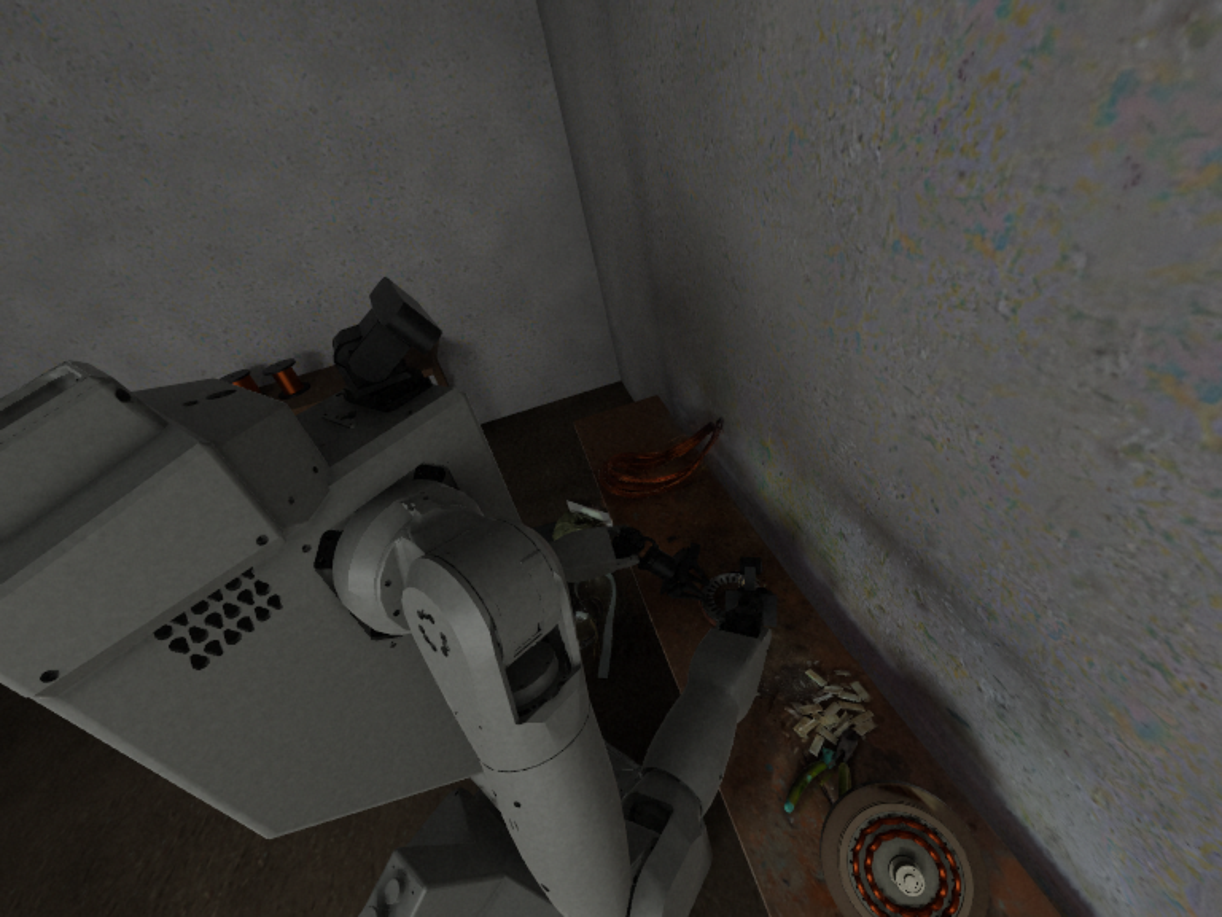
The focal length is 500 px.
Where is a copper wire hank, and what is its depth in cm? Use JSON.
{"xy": [622, 457], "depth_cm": 171.6}
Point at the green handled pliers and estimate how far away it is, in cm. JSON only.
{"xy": [847, 734], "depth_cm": 88.7}
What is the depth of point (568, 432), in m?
2.959
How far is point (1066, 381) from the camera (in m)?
0.490
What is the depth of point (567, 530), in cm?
219.2
